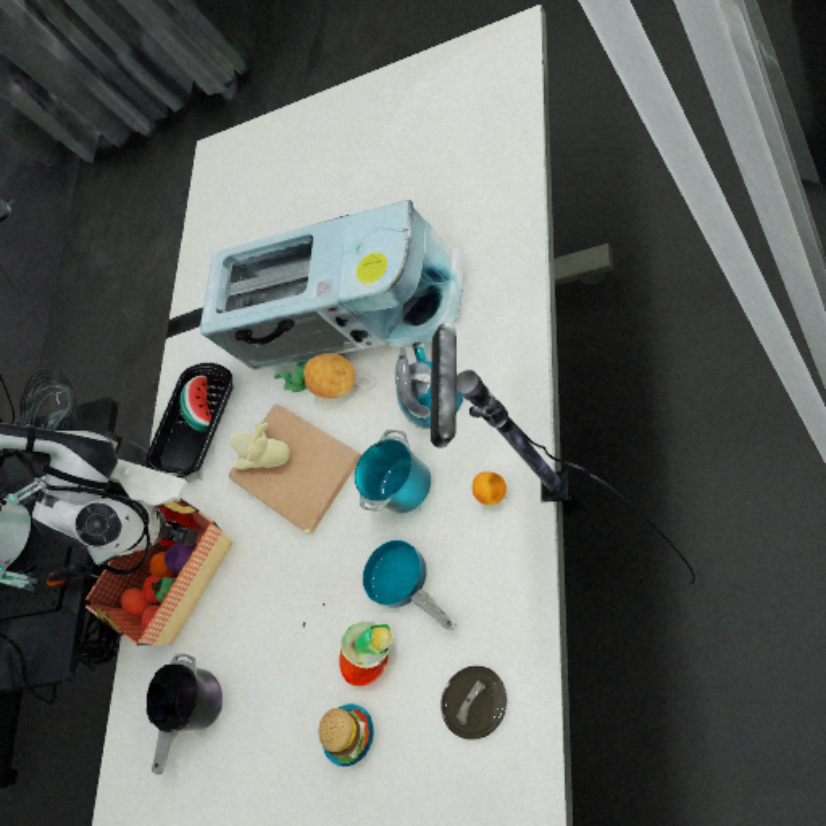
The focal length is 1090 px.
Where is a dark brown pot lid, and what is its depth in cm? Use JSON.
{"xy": [479, 688], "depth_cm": 168.5}
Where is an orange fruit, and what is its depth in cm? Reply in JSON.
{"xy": [481, 484], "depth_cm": 180.4}
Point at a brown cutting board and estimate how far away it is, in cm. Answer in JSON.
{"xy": [292, 492], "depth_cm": 204.0}
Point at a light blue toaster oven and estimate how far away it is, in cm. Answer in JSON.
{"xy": [404, 278], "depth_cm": 189.3}
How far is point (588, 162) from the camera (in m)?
3.05
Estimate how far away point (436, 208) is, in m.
2.19
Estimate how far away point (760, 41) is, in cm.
222.9
